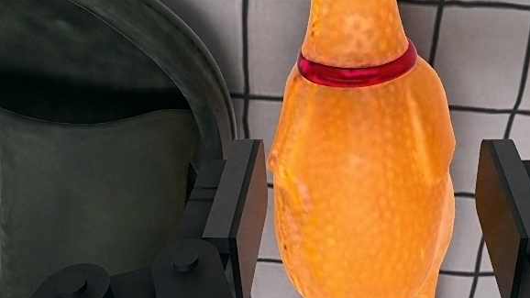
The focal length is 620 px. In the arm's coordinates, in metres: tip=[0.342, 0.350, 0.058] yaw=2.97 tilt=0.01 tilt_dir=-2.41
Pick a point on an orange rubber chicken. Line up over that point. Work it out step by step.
Orange rubber chicken: pixel (363, 118)
Going straight down, the gripper lands at: (366, 67)
Gap right in the image ≈ -0.001 m
Gap up in the image ≈ -0.016 m
Image right, in the arm's axes = (cos(yaw), sin(yaw)) = (cos(2.97), sin(2.97)) = (-0.985, 0.171)
Image up, in the arm's axes = (-sin(yaw), cos(yaw)) = (-0.171, -0.985)
Move = gap right × image right + gap up × image up = -0.001 × (-0.985, 0.171) + (-0.016) × (-0.171, -0.985) = (0.004, 0.016) m
Target = tip + move = (0.342, 0.350) + (0.004, 0.016) = (0.346, 0.366) m
Length of the move = √(0.004² + 0.016²) = 0.016 m
Lined up to begin with (within 0.02 m)? 0.016 < 0.02, so yes
